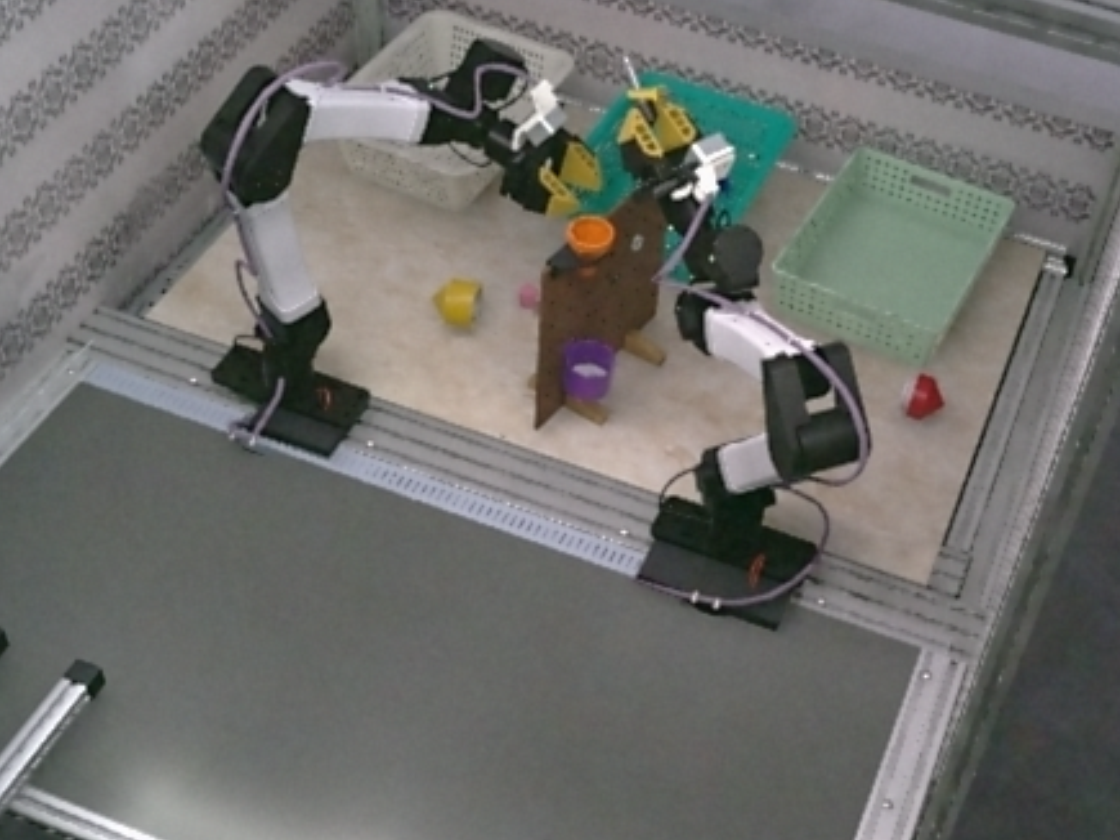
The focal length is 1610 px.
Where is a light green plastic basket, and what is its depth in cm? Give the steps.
Location: (879, 264)
Edge pixels: (803, 220), (973, 287)
Size in the image = sqrt((973 - 803)^2 + (287 - 220)^2) = 183 px
Physical size ≈ 26.4 cm
Distance from the camera = focal length * physical size / size in the image = 1610 * 26.4 / 183 = 232.3 cm
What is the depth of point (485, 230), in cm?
235.0
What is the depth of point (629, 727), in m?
1.81
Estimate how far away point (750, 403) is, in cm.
216.3
